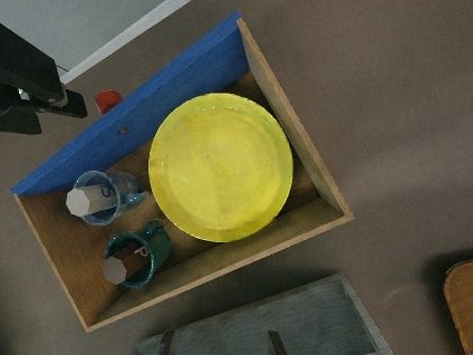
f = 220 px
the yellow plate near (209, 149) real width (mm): 186
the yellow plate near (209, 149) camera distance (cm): 29
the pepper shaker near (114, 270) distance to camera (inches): 11
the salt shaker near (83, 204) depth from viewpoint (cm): 28
